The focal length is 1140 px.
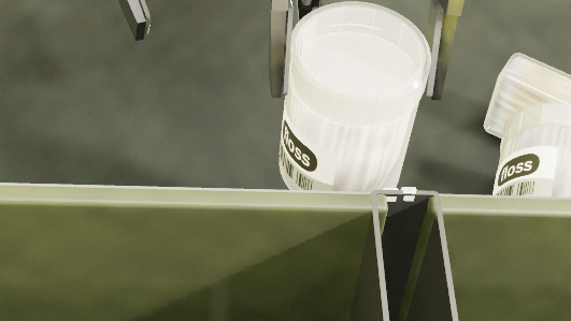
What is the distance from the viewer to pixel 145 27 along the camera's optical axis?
0.547m

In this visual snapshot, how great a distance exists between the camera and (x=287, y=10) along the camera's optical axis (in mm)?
488

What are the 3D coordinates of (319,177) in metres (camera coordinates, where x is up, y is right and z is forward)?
(-0.008, 0.016, 0.526)

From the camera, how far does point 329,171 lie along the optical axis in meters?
0.520

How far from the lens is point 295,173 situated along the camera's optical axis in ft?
1.760

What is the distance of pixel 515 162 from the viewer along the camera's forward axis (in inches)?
24.17

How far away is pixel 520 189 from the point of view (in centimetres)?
59.6

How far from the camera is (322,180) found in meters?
0.527

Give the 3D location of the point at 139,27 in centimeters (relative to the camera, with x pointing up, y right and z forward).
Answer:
(6.3, -6.8, 54.2)

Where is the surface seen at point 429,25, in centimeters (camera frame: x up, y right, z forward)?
(6.1, 6.4, 50.5)

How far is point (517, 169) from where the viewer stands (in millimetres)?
609

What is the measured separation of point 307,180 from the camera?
20.96 inches
